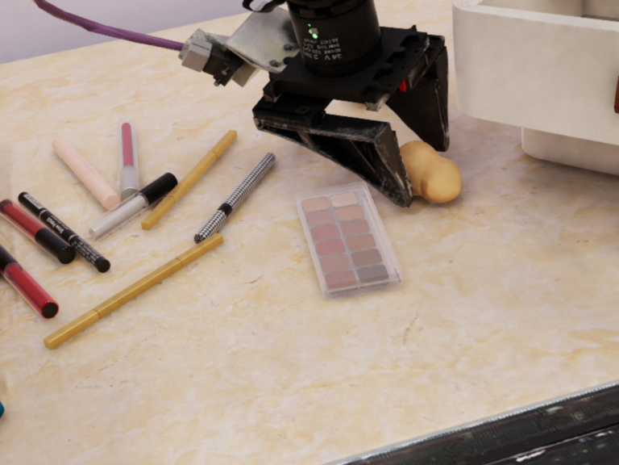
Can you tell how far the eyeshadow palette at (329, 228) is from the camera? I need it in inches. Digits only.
33.1
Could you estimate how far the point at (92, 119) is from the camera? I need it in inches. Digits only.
42.5
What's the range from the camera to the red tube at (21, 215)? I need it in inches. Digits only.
35.7
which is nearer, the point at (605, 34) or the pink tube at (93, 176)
point at (605, 34)
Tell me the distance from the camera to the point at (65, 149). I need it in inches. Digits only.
39.3
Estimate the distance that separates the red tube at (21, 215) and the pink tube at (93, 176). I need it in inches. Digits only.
2.8
